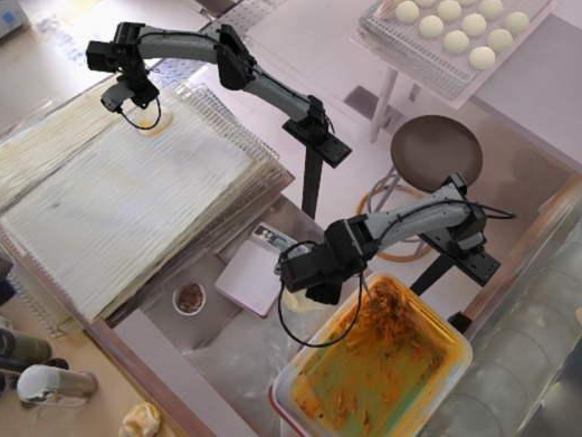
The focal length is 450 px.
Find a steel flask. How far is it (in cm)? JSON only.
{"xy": [57, 389], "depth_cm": 85.9}
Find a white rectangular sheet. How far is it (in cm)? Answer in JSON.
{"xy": [168, 188], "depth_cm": 118.5}
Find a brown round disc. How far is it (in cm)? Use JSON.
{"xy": [417, 151], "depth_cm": 146.7}
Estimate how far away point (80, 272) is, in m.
1.091
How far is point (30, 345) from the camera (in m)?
0.987
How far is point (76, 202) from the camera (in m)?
1.172
